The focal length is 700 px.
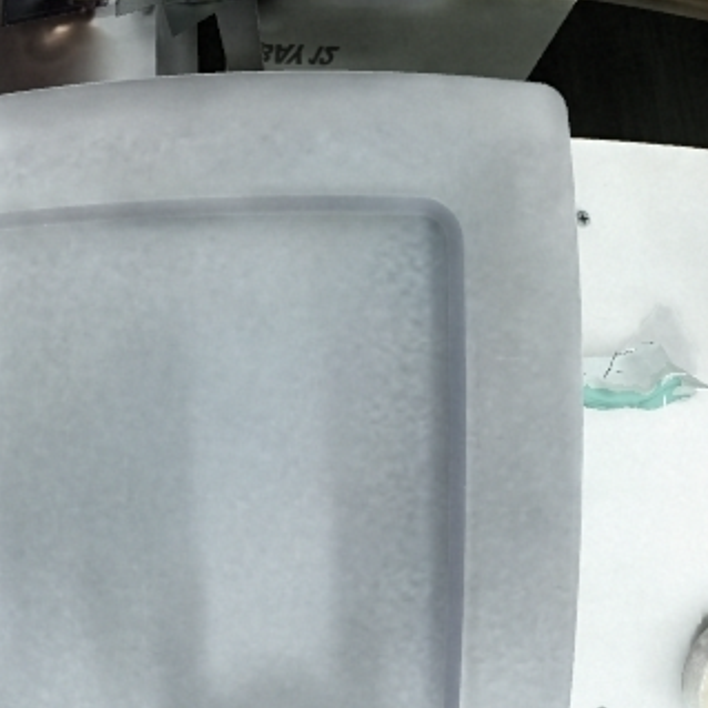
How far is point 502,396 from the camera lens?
0.110 metres

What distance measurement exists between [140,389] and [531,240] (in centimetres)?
6.8

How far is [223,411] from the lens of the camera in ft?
0.359

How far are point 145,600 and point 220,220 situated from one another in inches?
2.48

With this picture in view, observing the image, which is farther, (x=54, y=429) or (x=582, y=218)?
(x=582, y=218)

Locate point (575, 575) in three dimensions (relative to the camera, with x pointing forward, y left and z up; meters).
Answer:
(0.108, -0.037, -0.036)

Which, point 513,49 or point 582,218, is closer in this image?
point 582,218

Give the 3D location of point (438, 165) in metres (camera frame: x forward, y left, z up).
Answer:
(0.113, -0.014, 0.031)

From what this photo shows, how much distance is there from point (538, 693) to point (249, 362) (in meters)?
0.073

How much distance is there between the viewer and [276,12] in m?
0.848

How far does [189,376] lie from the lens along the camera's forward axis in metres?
0.110

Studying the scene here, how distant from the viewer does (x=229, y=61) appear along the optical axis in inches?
43.95

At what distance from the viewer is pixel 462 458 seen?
0.109 m

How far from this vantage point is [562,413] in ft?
0.361

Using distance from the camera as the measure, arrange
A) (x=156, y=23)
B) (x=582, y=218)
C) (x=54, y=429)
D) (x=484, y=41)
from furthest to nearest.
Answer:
(x=484, y=41), (x=156, y=23), (x=582, y=218), (x=54, y=429)

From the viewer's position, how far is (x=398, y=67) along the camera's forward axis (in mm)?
1013

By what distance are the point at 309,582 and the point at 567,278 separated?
65 millimetres

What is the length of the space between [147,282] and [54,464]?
3.3 cm

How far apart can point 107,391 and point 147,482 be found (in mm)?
16

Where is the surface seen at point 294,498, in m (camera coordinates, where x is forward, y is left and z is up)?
(0.109, 0.009, -0.023)

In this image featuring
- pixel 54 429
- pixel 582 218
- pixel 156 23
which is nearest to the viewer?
pixel 54 429

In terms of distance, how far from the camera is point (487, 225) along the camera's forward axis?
4.43 inches
